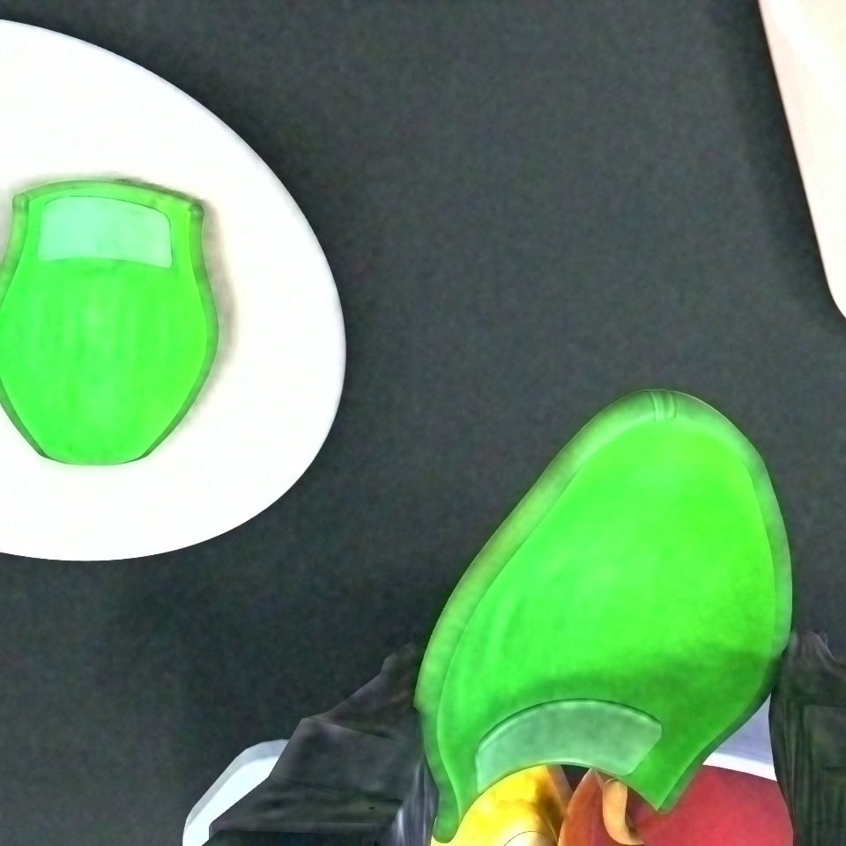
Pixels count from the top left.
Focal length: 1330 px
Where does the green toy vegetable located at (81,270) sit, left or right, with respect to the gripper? Left
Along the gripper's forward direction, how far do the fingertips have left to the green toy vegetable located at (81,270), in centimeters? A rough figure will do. 9 cm
